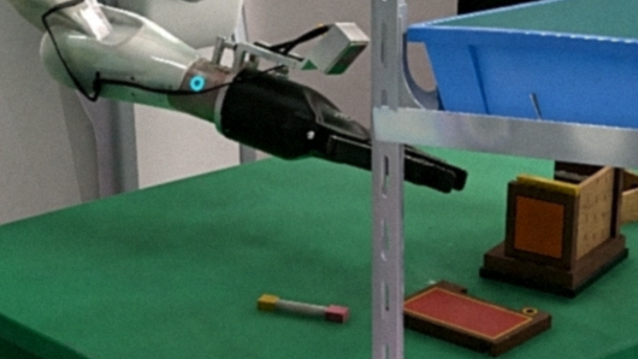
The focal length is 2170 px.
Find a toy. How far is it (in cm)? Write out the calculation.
Location: (335, 312)
Edges: (257, 301), (348, 316)
Span in the image = sqrt((348 - 257)**2 + (316 - 301)**2) = 92 px
Physical span ~ 8.6 cm
Depth = focal length * physical span / span in the image = 2170 * 8.6 / 92 = 202.8 cm
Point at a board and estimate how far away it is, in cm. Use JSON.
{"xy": [431, 307], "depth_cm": 196.7}
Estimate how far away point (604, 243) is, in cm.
209.8
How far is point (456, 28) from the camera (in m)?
1.61
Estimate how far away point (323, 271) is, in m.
2.08
